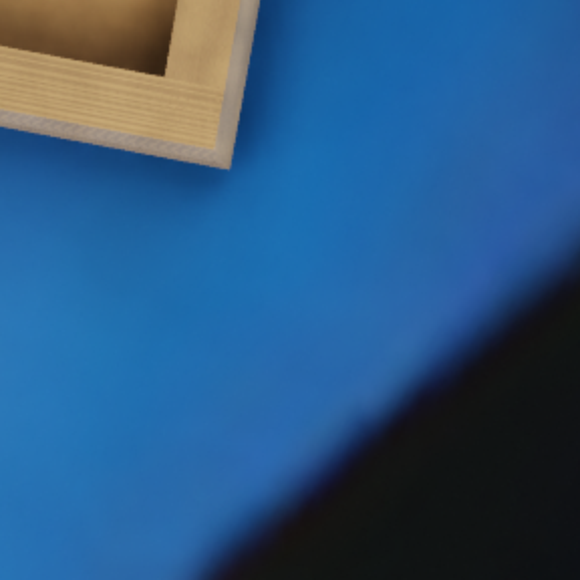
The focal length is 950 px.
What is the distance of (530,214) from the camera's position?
15.0 centimetres

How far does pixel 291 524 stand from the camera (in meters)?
0.154

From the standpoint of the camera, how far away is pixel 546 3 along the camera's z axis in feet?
0.492

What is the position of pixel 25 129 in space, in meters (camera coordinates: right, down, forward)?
(-0.041, -0.025, 0.150)

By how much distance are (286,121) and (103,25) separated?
31 millimetres

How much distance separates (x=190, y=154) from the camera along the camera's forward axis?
0.456 ft

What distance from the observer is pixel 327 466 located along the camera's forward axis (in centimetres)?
15.3

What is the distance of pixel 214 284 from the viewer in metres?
0.153

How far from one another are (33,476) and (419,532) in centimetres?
6.4

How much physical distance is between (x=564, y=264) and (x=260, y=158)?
5.1 cm

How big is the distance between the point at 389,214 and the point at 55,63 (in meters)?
0.056

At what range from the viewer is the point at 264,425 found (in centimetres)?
15.3

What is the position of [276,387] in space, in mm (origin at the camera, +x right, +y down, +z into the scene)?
(-2, 16, 153)

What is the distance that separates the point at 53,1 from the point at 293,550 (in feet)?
0.304

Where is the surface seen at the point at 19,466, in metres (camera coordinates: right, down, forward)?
(-0.044, 0.029, 0.154)

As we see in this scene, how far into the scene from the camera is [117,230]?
15.3 cm

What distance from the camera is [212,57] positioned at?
0.416ft

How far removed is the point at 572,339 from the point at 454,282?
0.021 m
